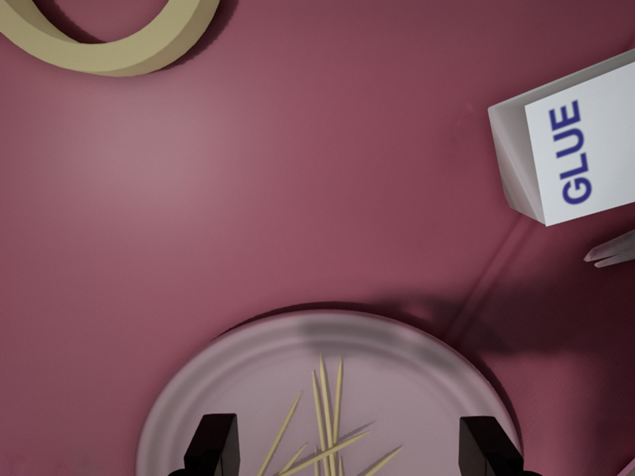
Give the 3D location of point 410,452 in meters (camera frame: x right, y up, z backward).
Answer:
(0.038, -0.088, -0.193)

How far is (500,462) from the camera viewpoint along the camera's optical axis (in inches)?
4.01

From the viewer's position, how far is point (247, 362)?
180mm

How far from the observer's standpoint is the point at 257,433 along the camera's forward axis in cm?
19.2

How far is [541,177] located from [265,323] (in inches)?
4.07

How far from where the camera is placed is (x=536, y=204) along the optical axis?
0.458 feet

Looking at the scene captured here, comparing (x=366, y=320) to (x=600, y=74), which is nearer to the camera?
(x=600, y=74)

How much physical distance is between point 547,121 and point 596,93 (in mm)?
15

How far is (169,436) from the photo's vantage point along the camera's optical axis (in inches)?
7.37

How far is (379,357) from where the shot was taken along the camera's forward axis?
0.180 m

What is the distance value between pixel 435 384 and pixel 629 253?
8.2 centimetres

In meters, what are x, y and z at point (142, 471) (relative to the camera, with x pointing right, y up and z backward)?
(-0.071, -0.094, -0.190)

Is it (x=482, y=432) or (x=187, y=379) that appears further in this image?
(x=187, y=379)

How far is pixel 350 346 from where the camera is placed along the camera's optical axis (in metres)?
0.178

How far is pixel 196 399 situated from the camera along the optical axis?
18.4 cm
